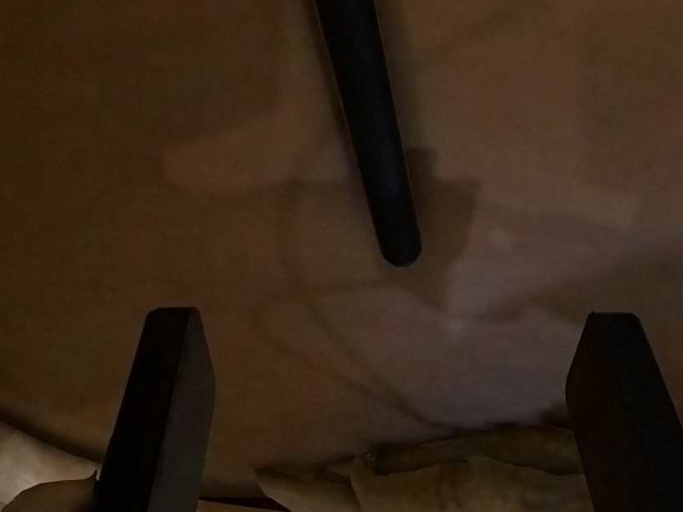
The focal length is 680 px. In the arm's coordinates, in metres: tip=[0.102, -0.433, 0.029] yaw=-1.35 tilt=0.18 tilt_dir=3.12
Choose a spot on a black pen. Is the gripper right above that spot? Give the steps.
Black pen: at (358, 22)
Going straight down, the gripper lands at: (393, 118)
Gap right in the picture: about -0.007 m
Gap up in the picture: about 0.023 m
Picture right, in the arm's axes = (cos(yaw), sin(yaw)) = (cos(-1.35), sin(-1.35)) = (0.219, -0.976)
Picture up, in the arm's axes = (-sin(yaw), cos(yaw)) = (0.976, 0.219)
Move = gap right * picture right + gap up * picture up = -0.007 * (0.219, -0.976) + 0.023 * (0.976, 0.219) = (0.021, 0.012) m
Goal = tip + move = (0.102, -0.433) + (0.021, 0.012) = (0.123, -0.421) m
Length of the move = sqrt(0.021^2 + 0.012^2) = 0.024 m
Lined up (within 0.02 m)? 0.024 >= 0.02, so no
